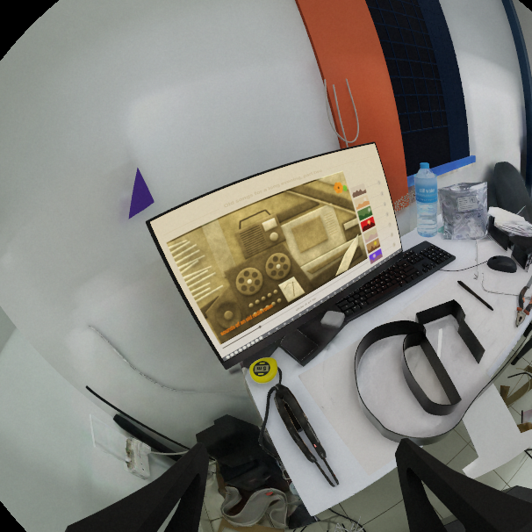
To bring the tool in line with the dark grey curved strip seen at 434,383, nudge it right.
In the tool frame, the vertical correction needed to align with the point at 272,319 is 0.099 metres down.
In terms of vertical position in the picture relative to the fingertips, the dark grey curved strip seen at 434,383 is further up.
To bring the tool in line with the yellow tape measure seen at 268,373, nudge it left.
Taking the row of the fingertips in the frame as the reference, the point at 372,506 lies below it.
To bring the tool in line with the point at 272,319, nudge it left.
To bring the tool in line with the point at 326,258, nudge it right.
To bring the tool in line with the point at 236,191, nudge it left.
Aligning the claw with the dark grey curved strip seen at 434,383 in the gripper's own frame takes 0.285 metres right and 0.205 metres down.
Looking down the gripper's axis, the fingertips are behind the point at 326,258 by 0.436 metres.
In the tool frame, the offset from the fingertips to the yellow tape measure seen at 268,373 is 0.052 metres left, 0.233 metres down and 0.377 metres forward.
